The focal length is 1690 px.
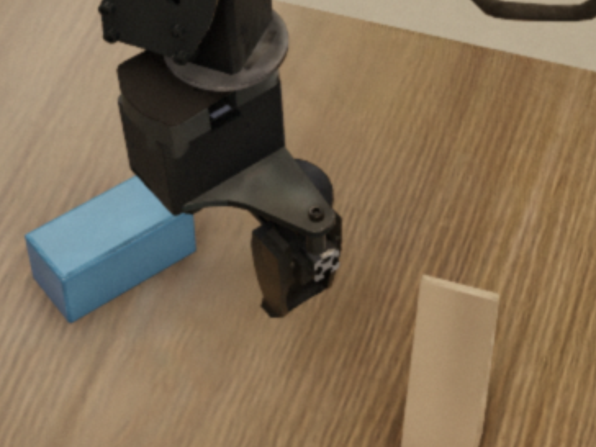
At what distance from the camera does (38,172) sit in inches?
28.87

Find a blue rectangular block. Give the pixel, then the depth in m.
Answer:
[90,248], 0.670 m

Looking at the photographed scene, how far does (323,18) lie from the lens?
0.789 meters

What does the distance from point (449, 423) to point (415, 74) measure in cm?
20.4

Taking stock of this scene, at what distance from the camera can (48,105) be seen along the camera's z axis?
0.758m

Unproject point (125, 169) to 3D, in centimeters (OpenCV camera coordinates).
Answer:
(-7.4, -2.3, 73.3)

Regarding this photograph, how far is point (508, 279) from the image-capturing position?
69.2 centimetres

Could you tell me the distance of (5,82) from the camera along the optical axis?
2.516ft

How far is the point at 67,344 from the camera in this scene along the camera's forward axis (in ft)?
2.219

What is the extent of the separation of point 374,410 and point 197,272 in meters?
0.098

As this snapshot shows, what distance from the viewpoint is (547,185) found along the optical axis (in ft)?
2.371

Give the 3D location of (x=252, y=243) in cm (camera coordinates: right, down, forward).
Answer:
(-1.6, 0.7, 58.5)

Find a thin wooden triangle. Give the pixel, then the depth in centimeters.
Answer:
[457, 352], 59.5 centimeters

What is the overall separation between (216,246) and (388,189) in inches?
3.09

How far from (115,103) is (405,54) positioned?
13.3 cm

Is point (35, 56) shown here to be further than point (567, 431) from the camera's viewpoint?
Yes

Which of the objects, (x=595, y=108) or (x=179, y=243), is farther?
(x=595, y=108)

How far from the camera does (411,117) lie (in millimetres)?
749

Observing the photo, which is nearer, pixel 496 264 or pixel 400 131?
pixel 496 264
